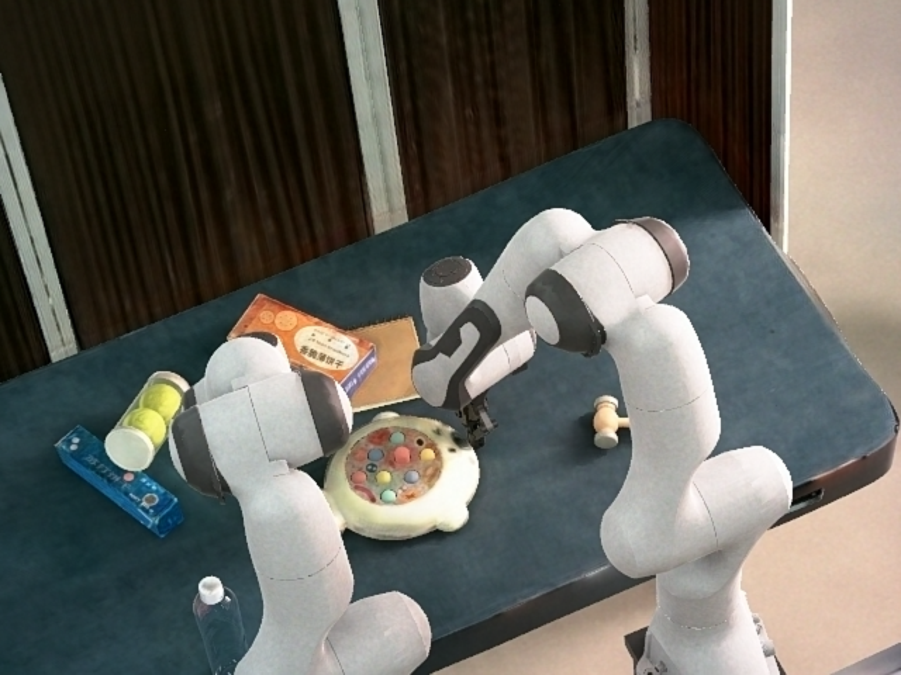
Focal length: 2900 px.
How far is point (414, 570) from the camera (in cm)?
408.1
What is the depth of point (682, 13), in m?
4.730
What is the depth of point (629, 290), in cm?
354.1
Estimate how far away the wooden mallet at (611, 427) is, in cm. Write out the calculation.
Actual size ≈ 7.6 cm
Edges: (611, 396), (611, 446)
Size in pixels = 446 - 396 = 50 px
Distance = focal length × actual size / size in pixels = 2900 × 7.6 / 50 = 440.8 cm
